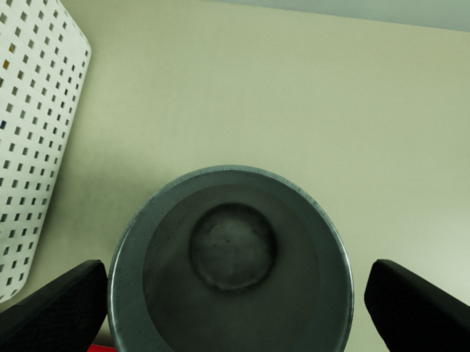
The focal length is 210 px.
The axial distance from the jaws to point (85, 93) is 11 centimeters.
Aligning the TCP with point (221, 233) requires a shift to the left.
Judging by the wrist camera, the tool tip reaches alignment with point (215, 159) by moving up.
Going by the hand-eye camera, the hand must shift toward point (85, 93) up.
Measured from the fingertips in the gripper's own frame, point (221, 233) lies 1 centimeter to the left, 2 centimeters down and 6 centimeters forward.
